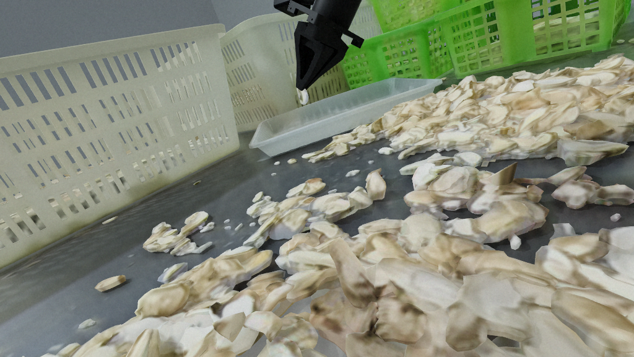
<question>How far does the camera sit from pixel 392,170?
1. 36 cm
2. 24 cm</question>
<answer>2</answer>
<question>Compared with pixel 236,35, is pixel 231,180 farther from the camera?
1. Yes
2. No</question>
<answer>2</answer>
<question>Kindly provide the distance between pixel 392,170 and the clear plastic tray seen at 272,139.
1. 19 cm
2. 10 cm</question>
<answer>1</answer>
